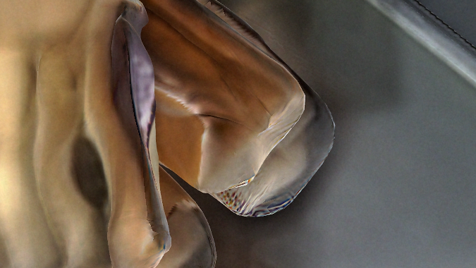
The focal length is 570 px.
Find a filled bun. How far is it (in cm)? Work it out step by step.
Position in the image: (214, 80)
Endpoints: (155, 143), (239, 33)
Span in pixels = sqrt((239 - 155)^2 + (143 - 33)^2) = 138 px
Actual span: about 5.1 cm
Depth = focal length * actual span / span in pixels = 570 * 5.1 / 138 = 21.1 cm
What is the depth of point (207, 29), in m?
0.206
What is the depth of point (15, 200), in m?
0.172
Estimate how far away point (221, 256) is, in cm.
26.7
